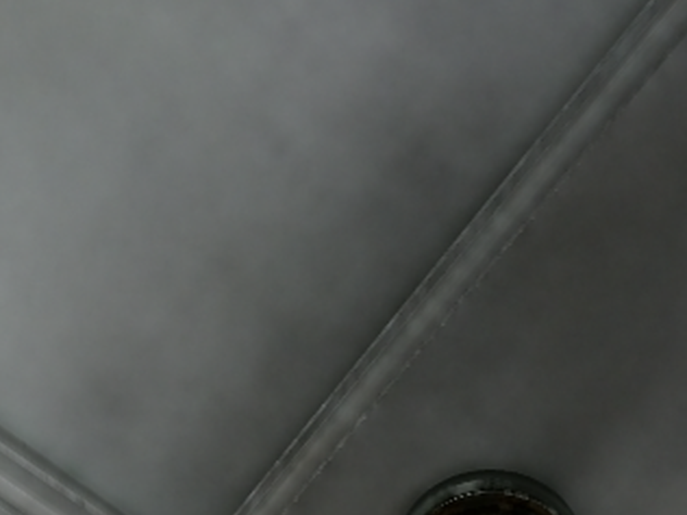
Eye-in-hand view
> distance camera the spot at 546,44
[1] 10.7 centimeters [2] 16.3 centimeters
[2]
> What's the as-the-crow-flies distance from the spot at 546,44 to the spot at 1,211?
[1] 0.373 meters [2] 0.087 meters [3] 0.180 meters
[3]
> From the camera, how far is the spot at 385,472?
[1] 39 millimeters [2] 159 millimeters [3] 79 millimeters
[2]
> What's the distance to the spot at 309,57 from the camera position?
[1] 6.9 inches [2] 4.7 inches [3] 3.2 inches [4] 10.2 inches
[1]
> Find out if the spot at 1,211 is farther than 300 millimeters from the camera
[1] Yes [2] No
[2]
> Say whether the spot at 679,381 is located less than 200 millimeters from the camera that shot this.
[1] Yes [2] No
[1]
